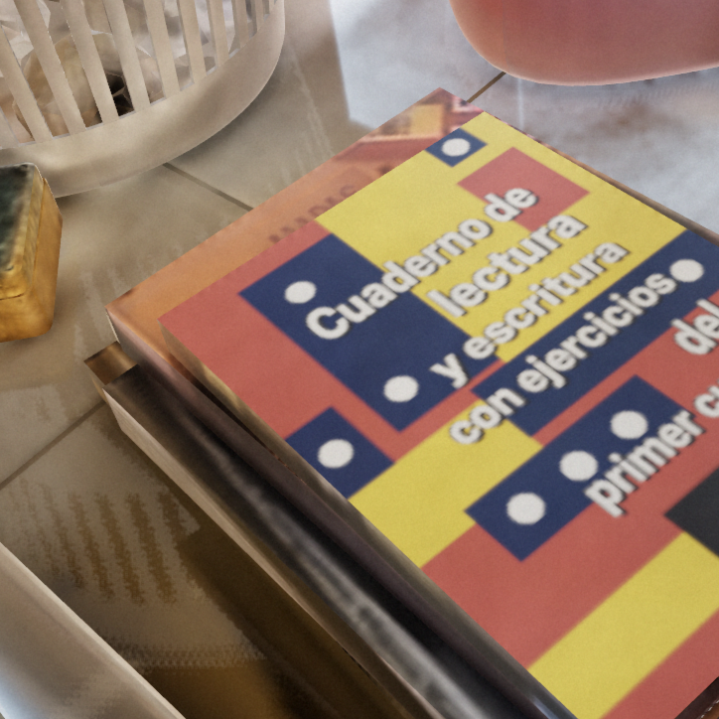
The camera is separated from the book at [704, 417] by 0.26 m.
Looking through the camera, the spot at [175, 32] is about 0.49 m away.
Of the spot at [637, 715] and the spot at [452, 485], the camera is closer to the spot at [637, 715].
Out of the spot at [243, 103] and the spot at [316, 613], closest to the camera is the spot at [316, 613].
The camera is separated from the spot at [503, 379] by 0.28 m.
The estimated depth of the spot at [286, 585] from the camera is 0.30 m.
